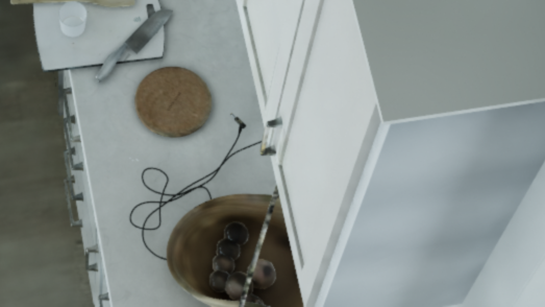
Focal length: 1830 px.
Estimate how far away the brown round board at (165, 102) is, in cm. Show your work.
Actual size ≈ 18.2 cm
Opposite edges: (134, 102), (211, 102)
Size in pixels = 211 - 134 = 77 px
Depth = focal length · actual size / size in pixels = 1830 · 18.2 / 77 = 432.5 cm
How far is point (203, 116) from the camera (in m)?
4.316
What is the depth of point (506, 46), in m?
2.705
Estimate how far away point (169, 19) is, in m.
4.436
